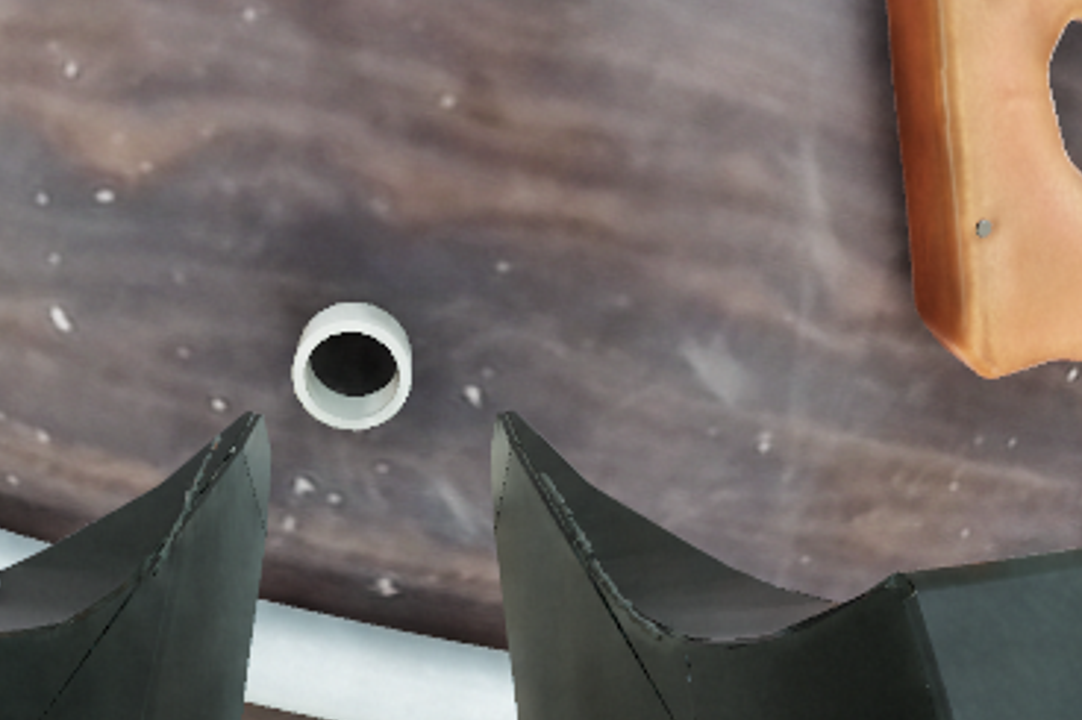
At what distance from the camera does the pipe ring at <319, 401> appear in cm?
around 17.5 centimetres
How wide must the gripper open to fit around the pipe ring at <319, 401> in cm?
around 2.1 centimetres
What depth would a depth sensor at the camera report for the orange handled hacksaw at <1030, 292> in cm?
around 15.5 centimetres
